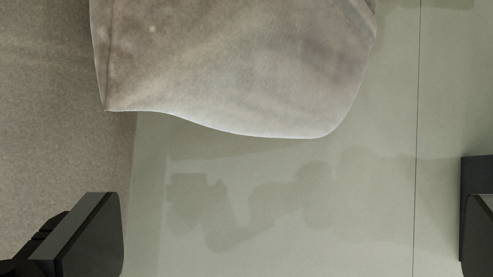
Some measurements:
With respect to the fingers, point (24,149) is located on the left.
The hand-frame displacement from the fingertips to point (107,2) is 85 millimetres to the left, 45 millimetres up and 133 millimetres forward.
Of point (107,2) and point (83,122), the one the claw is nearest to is point (107,2).
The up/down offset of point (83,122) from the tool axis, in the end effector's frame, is 40 millimetres down.
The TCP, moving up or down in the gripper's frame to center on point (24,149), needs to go 50 millimetres down.
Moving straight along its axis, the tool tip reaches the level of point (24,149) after 200 millimetres.
